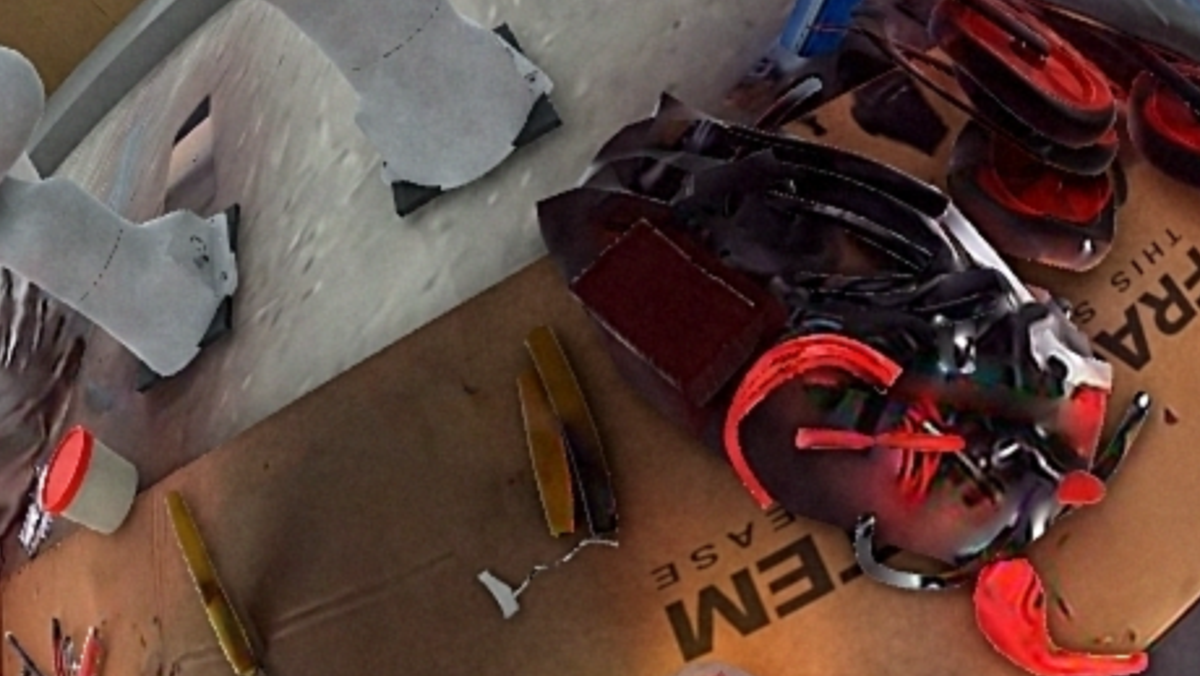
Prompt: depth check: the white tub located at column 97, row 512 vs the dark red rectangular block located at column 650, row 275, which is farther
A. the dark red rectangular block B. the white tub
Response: B. the white tub

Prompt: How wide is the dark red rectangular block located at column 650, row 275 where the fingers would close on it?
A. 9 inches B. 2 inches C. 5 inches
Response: B. 2 inches

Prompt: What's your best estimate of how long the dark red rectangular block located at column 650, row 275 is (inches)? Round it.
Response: 4 inches

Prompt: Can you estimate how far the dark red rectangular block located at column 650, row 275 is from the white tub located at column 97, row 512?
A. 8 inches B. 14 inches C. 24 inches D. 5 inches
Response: C. 24 inches

